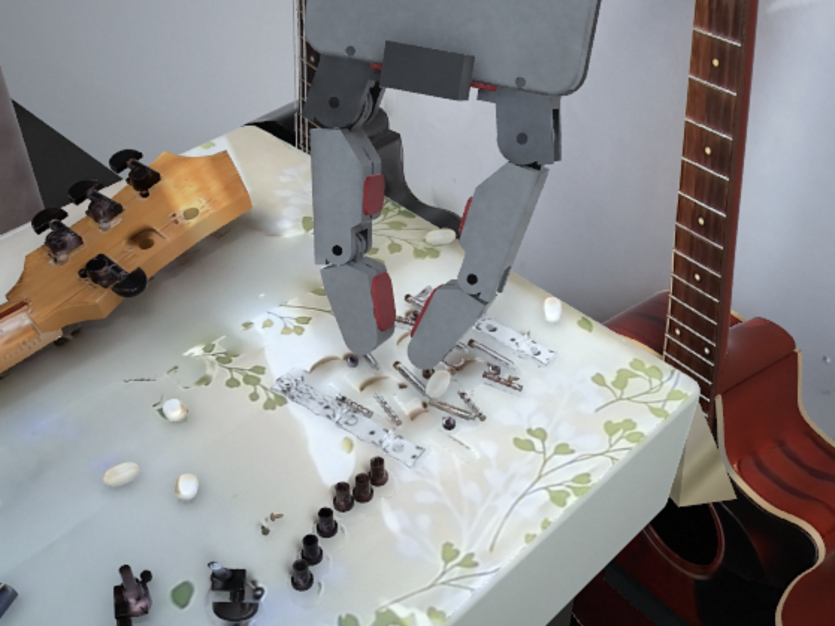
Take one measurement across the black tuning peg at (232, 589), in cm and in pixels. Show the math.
Real span ≈ 2.5 cm
Opposite edges: (231, 569), (236, 621)
Span in the image = √((236 - 231)² + (621 - 569)²) = 52 px
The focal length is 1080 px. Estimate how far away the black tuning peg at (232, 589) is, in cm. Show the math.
Distance = focal length × real span / span in the image = 1080 × 2.5 / 52 = 51.9 cm
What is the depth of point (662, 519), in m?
1.137
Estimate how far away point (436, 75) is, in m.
0.521
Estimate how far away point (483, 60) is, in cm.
53.7
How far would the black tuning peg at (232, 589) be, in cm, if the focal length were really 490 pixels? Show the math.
Distance = focal length × real span / span in the image = 490 × 2.5 / 52 = 23.6 cm
